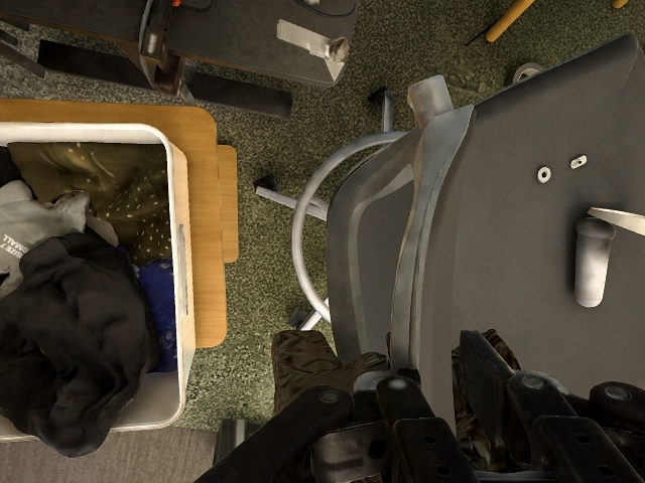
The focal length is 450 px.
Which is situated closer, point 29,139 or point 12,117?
point 29,139

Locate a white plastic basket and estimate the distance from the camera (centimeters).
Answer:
(156, 410), 46.9 centimeters

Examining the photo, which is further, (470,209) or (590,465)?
(470,209)

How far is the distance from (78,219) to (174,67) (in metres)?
0.21

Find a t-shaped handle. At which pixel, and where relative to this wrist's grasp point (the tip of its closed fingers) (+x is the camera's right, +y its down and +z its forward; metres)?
[591,290], offset (0.303, 0.021, 0.413)

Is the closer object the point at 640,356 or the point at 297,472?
the point at 297,472

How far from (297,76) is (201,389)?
1055 mm

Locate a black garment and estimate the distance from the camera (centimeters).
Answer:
(77, 287), 47.5 centimeters

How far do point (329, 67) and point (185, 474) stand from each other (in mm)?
1273

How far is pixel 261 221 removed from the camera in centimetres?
127.2

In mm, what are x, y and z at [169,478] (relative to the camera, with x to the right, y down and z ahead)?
(-448, 696, 1326)

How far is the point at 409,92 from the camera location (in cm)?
32.1

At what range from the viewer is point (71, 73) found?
1075 millimetres

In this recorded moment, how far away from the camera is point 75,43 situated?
113.5 cm

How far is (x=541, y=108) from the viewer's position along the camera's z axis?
0.55m

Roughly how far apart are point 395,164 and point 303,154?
93.6cm

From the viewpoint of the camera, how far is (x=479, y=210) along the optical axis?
1.867ft

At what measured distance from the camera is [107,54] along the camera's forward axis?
3.539 feet

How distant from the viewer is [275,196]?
3.781 ft

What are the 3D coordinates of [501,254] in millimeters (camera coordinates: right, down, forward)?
(232, 16, 586)
